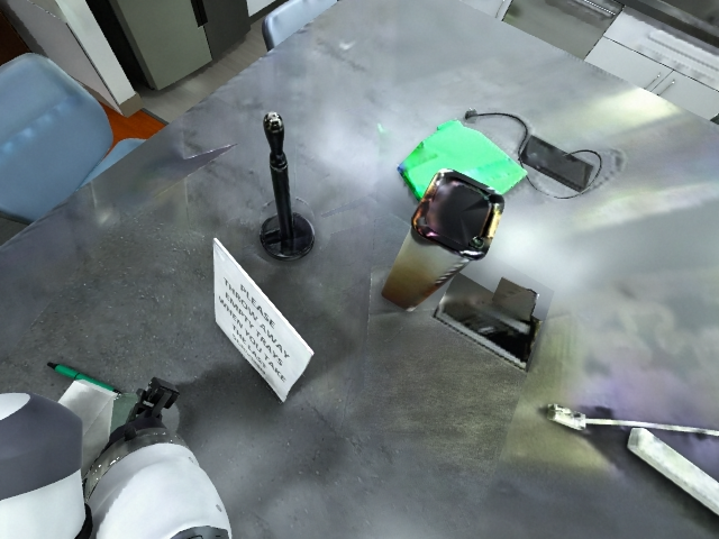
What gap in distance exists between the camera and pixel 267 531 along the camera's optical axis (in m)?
0.501

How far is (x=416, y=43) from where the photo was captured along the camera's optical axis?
43.12 inches

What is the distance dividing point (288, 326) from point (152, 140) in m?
0.683

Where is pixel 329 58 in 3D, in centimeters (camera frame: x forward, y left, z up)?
(99.6, 9.3, 65.8)

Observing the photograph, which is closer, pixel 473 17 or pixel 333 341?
pixel 333 341

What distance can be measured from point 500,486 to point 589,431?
0.224 meters

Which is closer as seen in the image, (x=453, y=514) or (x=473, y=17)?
(x=453, y=514)

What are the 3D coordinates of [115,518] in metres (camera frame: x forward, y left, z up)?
(0.216, 0.165, -0.168)

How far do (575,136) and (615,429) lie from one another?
0.847 meters

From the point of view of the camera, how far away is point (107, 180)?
71.4 cm

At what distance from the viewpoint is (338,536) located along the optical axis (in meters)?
0.512

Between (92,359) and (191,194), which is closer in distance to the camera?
(92,359)

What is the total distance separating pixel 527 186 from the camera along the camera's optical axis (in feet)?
2.918

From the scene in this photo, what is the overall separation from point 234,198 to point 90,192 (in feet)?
0.982

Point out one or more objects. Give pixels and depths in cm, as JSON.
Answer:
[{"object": "white power strip", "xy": [707, 491], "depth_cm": 59.2}, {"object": "white sign", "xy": [235, 300], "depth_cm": 48.2}, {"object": "tall brown container", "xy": [436, 262], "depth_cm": 46.7}, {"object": "black stand", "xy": [290, 230], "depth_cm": 67.0}]

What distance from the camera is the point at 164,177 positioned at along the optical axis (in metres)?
0.737

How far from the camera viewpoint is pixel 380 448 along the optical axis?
1.875 ft

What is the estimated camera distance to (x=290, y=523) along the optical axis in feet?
1.671
